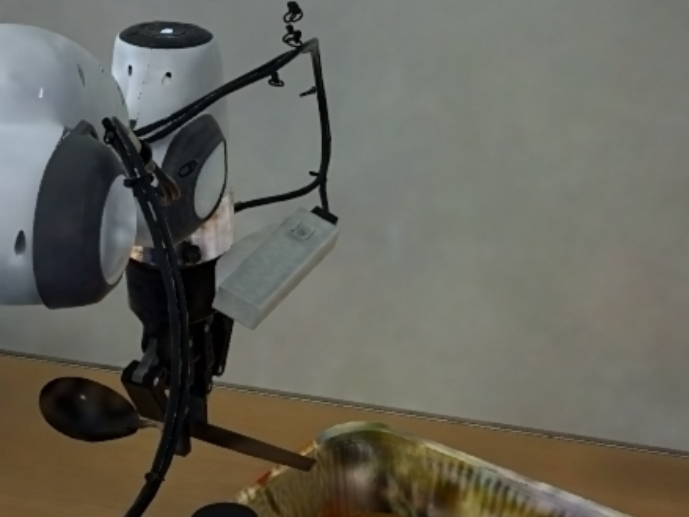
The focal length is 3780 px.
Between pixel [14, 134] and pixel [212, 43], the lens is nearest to pixel [14, 134].
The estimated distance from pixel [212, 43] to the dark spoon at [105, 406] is 0.36 m.
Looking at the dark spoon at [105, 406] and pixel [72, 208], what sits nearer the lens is pixel [72, 208].
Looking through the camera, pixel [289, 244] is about 2.84 m away.
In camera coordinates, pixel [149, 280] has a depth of 2.83 m.
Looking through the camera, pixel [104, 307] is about 3.26 m away.
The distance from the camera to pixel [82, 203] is 2.28 m.
